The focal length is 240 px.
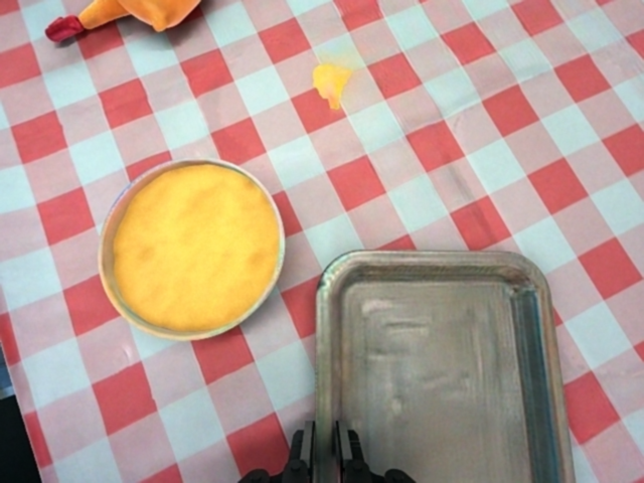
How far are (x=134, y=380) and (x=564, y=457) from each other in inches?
12.60

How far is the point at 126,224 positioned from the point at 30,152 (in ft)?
0.517

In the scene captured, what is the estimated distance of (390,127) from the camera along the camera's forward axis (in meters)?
0.219

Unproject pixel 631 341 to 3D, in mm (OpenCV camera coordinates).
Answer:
(251, 81, 195)

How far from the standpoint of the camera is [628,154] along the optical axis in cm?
21.8

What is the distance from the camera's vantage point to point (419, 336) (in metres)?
0.183

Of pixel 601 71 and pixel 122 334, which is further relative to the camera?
pixel 601 71

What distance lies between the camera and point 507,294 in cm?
19.5

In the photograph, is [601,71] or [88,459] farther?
[601,71]

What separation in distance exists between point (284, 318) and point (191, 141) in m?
0.180

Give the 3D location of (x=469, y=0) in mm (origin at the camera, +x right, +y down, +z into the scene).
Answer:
(147, -241, 239)

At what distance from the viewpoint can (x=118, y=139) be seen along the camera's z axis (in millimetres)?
217

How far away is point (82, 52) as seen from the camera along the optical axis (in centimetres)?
23.0

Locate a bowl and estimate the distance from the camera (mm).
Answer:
(107, 282), 147 mm

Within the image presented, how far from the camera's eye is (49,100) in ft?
0.726

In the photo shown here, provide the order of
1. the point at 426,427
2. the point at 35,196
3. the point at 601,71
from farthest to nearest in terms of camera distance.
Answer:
the point at 601,71
the point at 35,196
the point at 426,427

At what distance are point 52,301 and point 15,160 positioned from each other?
132mm

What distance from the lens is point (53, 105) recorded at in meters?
0.221
